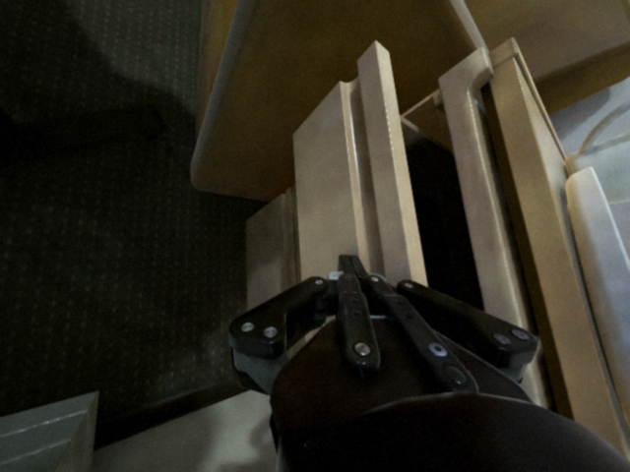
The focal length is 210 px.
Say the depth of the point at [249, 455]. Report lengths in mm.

361 millimeters

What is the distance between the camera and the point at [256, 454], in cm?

36.2 centimeters

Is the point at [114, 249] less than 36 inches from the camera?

Yes

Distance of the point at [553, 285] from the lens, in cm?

15.0 centimeters

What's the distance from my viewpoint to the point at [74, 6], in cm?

58.8 centimeters

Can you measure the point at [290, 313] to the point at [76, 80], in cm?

90.5 centimeters

